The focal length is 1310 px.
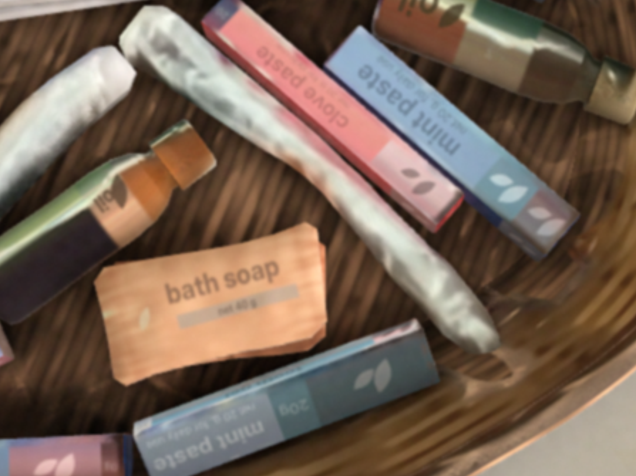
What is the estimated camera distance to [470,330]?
0.479m

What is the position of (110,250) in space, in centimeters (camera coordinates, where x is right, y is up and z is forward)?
(-7.6, -0.5, 48.7)

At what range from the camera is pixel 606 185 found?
49.6 cm

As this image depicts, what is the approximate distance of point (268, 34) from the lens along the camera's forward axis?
1.618 feet

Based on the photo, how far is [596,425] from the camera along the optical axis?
0.499m

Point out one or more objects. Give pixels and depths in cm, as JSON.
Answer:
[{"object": "small oil bottle", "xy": [508, 33], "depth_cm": 48.9}, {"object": "orange soap packet", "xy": [281, 282], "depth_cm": 46.7}, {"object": "toothpaste carton", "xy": [96, 475], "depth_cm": 46.9}]

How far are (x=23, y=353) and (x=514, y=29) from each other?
0.726 feet

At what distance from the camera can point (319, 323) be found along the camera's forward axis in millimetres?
468

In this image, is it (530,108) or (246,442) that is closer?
(246,442)

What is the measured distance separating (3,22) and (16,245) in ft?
0.310

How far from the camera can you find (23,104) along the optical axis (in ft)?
1.652

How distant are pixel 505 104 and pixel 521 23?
34 millimetres

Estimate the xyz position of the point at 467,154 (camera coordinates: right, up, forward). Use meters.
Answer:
(0.055, 0.031, 0.484)

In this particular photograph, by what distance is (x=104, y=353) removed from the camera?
49.8cm

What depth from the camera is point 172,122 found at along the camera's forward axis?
509 mm

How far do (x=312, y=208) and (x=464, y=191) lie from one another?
6.0 cm
